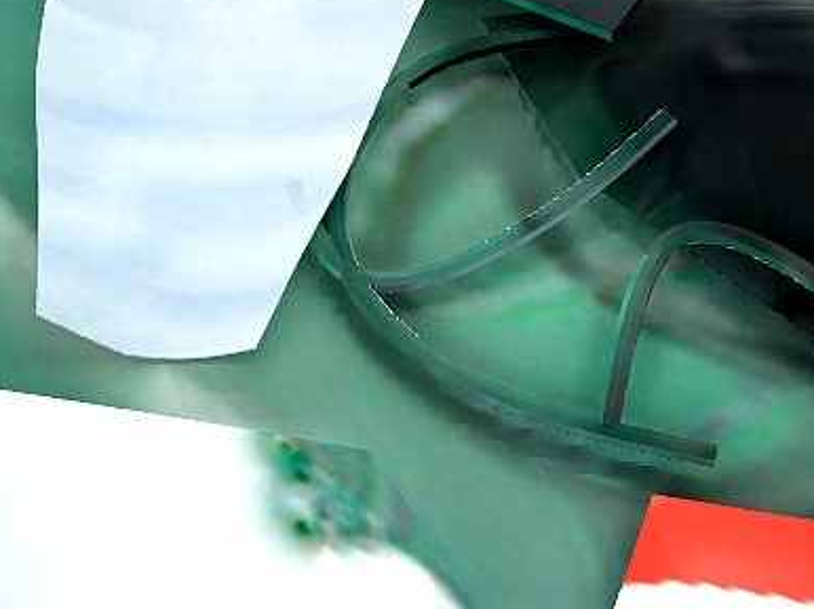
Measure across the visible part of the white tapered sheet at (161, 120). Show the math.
Physical size: about 7.4 cm
Opposite edges: (36, 65), (332, 197)
Apparent size = sqrt((332 - 36)^2 + (197 - 65)^2) = 324 px
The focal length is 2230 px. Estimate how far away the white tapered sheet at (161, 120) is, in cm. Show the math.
Distance from the camera = focal length * physical size / apparent size = 2230 * 7.4 / 324 = 50.9 cm
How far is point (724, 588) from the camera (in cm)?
44.8
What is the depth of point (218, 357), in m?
0.49
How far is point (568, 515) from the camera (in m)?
0.47
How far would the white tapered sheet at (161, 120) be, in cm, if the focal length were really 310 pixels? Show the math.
Distance from the camera = focal length * physical size / apparent size = 310 * 7.4 / 324 = 7.1 cm
